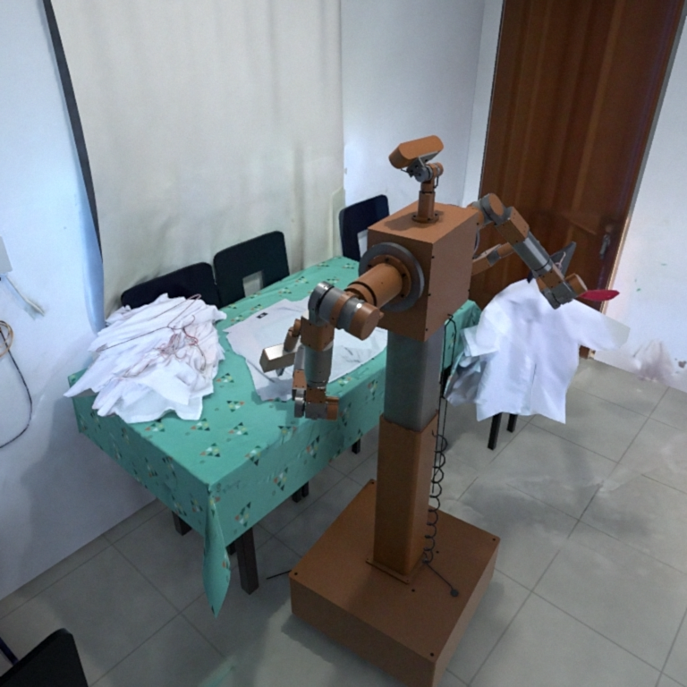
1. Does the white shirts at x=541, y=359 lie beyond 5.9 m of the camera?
No.
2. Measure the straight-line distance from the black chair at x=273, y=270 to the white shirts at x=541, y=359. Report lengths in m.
1.2
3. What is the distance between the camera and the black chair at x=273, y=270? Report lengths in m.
2.7
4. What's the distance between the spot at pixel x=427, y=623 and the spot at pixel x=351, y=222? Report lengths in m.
1.9
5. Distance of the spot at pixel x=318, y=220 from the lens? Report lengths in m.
2.8
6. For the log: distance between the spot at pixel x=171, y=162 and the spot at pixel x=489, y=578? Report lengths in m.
1.9
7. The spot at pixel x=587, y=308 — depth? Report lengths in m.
2.3
